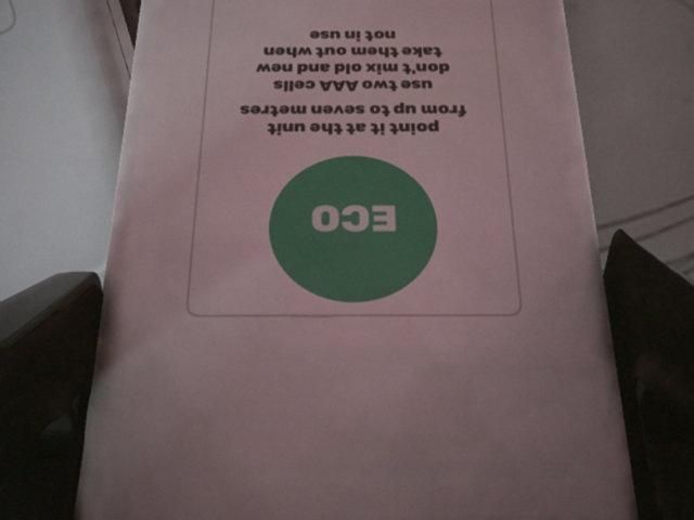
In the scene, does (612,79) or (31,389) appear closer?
(31,389)

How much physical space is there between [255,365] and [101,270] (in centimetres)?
6.2

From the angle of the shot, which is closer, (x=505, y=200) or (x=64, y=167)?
(x=505, y=200)

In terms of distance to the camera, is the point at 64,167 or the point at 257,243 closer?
the point at 257,243

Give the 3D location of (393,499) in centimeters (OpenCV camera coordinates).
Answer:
(0.4, 2.1, 6.9)

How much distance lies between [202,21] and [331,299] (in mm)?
38

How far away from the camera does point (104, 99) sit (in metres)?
0.128

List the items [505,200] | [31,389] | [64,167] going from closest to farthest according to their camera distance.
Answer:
[31,389] → [505,200] → [64,167]

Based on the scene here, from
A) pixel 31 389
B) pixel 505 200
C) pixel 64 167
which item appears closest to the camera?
pixel 31 389

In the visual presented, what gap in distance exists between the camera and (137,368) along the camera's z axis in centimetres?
7.4

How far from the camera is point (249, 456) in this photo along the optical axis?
0.232 feet

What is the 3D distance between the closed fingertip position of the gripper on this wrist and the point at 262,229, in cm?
1.3

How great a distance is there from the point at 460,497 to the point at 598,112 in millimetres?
90

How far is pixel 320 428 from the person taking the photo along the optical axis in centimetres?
7.2

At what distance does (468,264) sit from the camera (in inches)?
3.08

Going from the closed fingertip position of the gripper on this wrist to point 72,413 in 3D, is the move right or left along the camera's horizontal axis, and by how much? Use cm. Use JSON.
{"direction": "left", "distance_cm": 2.6}

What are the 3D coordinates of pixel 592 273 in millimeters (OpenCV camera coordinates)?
(24, 1, 78)

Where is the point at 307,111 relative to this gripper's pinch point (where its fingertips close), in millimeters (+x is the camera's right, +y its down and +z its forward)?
(-5, -22, 3)

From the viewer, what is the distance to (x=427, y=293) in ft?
0.253

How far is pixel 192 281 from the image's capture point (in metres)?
0.078

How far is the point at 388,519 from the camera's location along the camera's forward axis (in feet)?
0.224

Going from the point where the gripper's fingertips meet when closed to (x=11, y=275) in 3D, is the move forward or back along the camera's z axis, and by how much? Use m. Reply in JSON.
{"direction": "forward", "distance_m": 0.045}

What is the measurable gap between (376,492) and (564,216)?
3.4 centimetres

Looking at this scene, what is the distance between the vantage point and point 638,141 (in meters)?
0.137

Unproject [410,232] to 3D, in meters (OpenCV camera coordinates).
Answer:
(0.006, -0.003, 0.080)

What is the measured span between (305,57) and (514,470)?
0.049 meters

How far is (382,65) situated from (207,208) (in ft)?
0.084
